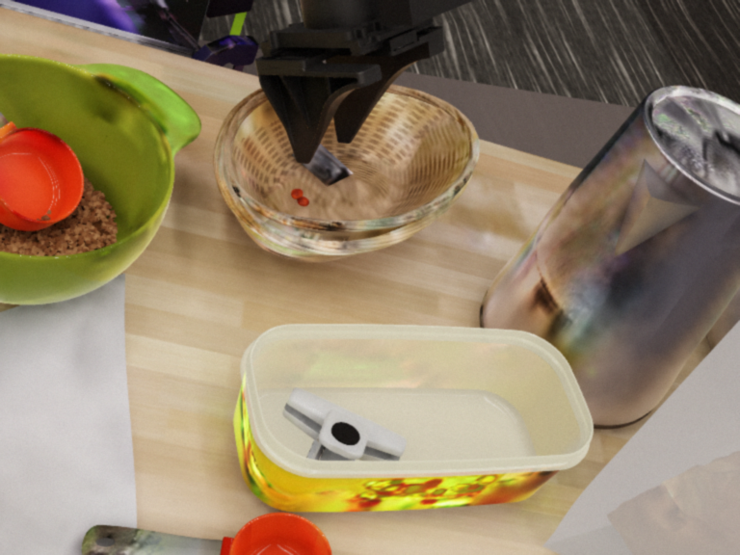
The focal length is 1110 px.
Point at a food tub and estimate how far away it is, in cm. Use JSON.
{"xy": [532, 429], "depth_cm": 78.8}
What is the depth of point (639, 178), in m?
0.70
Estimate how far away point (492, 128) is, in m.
2.73
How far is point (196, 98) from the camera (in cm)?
91.8
